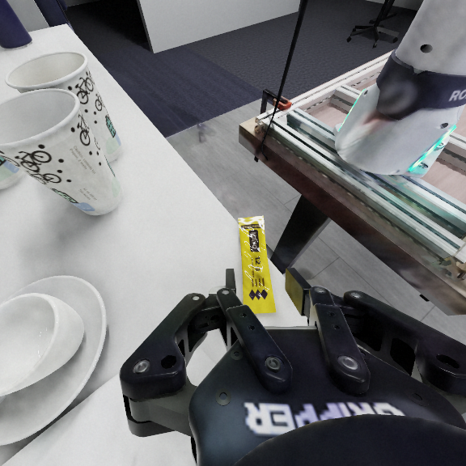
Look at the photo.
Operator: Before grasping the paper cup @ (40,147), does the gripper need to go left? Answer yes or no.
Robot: Yes
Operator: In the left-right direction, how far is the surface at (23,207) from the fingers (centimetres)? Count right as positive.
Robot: -31.4
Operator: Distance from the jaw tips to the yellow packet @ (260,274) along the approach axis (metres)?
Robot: 0.025
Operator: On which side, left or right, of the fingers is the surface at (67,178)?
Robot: left
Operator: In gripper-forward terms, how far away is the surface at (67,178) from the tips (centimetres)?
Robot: 3.6
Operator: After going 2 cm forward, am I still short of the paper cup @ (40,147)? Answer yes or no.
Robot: No
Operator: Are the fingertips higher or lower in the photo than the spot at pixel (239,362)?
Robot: Higher
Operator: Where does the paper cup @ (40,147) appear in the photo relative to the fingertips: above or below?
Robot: Above
